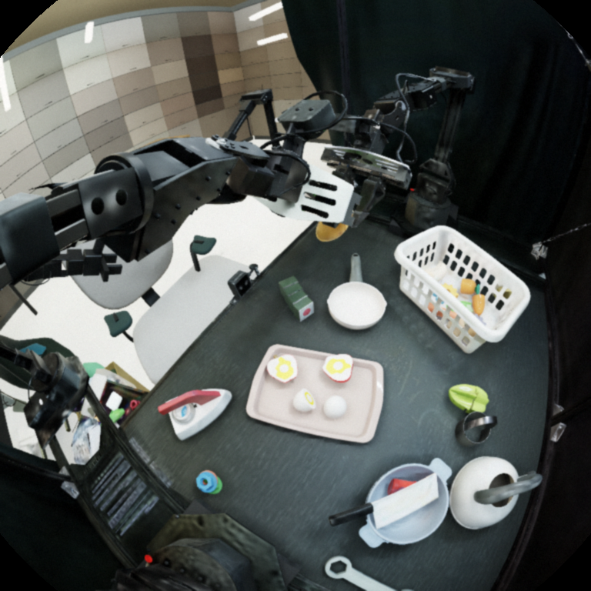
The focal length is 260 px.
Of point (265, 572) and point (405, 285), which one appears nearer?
point (265, 572)

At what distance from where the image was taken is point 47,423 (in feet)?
1.17

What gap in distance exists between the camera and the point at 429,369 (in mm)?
430

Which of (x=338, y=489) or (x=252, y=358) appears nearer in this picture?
(x=338, y=489)

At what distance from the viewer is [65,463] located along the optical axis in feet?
1.02

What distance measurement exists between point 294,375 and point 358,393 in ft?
0.38

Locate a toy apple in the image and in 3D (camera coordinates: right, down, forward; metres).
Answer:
(284, 364), at (-0.020, 0.121, 0.447)

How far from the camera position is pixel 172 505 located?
11.48 inches

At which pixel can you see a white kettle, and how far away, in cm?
(492,483), 26.3 cm

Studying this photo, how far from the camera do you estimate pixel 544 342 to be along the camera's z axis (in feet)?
1.35

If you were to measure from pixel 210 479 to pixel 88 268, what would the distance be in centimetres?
46.8

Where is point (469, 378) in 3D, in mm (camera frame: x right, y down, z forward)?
(331, 157, 403)

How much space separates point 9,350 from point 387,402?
73.1 centimetres

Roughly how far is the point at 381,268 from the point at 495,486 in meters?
0.54

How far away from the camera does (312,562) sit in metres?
0.24

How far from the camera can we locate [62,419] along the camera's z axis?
0.37m

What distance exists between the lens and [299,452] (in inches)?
14.25

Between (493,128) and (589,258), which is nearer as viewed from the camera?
(589,258)

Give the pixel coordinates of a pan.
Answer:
(358, 299)

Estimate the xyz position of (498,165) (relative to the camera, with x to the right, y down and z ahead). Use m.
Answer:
(0.604, -0.389, 0.545)

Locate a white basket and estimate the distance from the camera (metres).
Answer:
(492, 318), 0.474 metres
